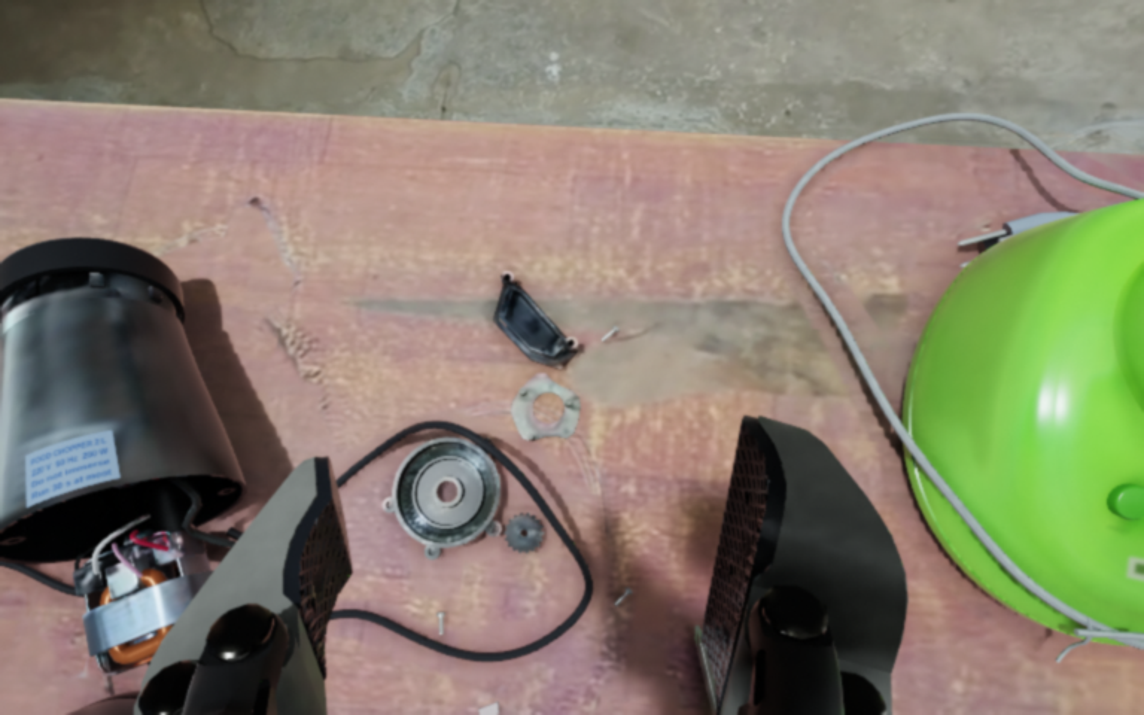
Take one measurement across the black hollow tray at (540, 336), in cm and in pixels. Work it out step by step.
Real size ≈ 5.7 cm
Opposite edges: (500, 295), (567, 364)
Size in the image = √((567 - 500)² + (364 - 295)²) = 96 px
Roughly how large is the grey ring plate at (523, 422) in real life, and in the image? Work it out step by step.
Real size ≈ 3.9 cm
Opposite edges: (511, 406), (580, 406)
Size in the image = 580 - 511 = 69 px
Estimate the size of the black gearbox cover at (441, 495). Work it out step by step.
Real size ≈ 5.8 cm
Opposite edges: (396, 513), (498, 474)
Size in the image = √((498 - 396)² + (513 - 474)²) = 109 px
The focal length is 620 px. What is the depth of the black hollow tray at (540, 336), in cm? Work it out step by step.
Distance = focal length · real size / size in the image = 620 · 5.7 / 96 = 36.8 cm
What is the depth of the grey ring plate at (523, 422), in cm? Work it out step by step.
Distance = focal length · real size / size in the image = 620 · 3.9 / 69 = 35.0 cm
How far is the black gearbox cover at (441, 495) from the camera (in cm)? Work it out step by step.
Distance = focal length · real size / size in the image = 620 · 5.8 / 109 = 33.0 cm
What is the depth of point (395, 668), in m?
0.321
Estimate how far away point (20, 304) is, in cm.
29.1
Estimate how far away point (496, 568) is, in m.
0.333
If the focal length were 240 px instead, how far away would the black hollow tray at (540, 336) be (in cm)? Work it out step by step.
Distance = focal length · real size / size in the image = 240 · 5.7 / 96 = 14.2 cm
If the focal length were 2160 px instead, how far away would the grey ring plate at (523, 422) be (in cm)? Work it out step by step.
Distance = focal length · real size / size in the image = 2160 · 3.9 / 69 = 122.1 cm
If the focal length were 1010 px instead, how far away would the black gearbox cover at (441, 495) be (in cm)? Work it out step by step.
Distance = focal length · real size / size in the image = 1010 · 5.8 / 109 = 53.7 cm
